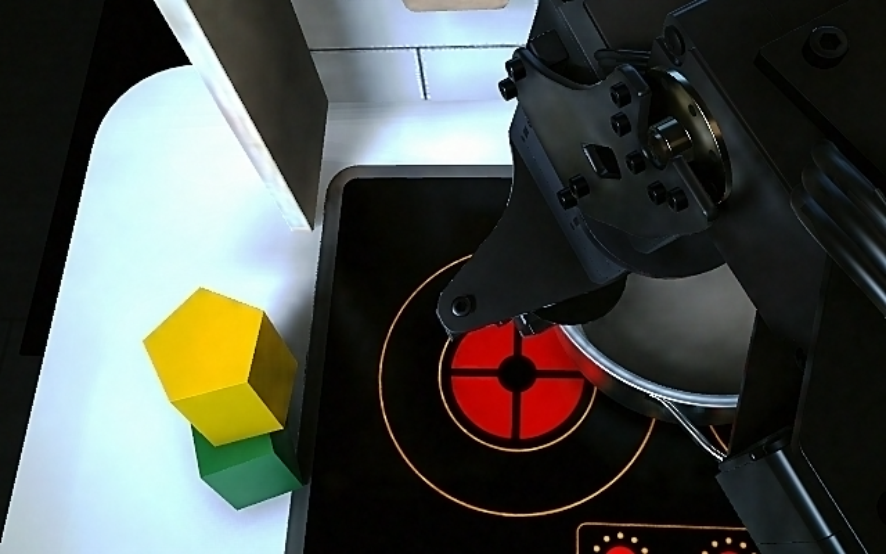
Before I do anything, I need to know how wide the yellow block @ <234, 364> is. (Unit: cm)

5.3cm

Find the distance between the yellow block @ <234, 364> and the green block @ <242, 485>. (Unit: cm)

6.2cm

What distance is the yellow block @ <234, 364> from the camera at? (Unit: cm)

28.9cm

